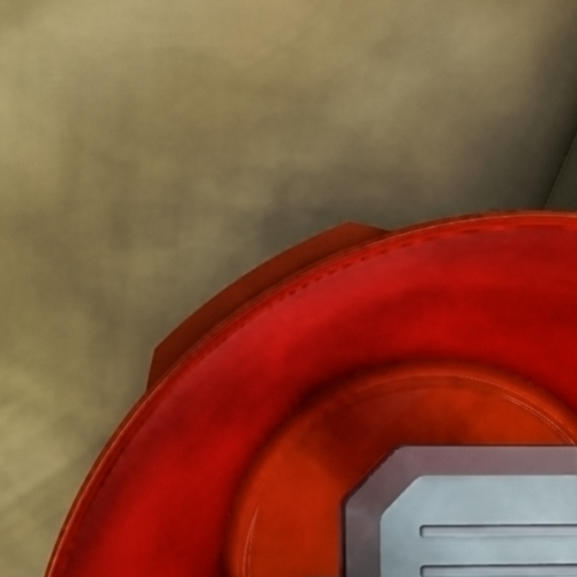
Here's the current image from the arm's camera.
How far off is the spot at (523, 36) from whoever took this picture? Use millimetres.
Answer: The camera is 217 millimetres from the spot at (523, 36).
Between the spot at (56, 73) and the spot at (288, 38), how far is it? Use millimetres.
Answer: They're about 49 millimetres apart.
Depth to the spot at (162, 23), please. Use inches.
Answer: 8.5 inches.
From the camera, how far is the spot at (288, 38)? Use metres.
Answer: I'd say 0.216 metres.
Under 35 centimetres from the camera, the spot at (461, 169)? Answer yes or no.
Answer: yes
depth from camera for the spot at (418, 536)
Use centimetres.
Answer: Looks like 15.0 centimetres.
